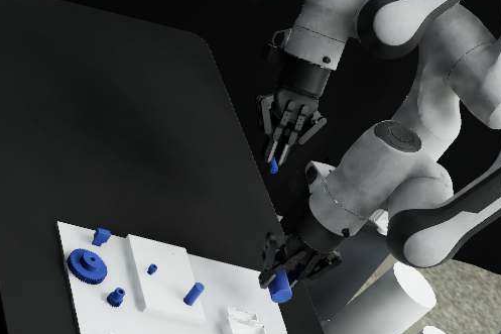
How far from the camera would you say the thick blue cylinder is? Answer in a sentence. That's 2.34 metres.
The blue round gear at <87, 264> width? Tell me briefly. Looks like 0.06 metres.
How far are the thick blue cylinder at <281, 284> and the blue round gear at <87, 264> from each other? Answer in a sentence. That's roughly 0.32 metres.
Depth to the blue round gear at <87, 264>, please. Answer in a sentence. It's about 2.21 metres away.
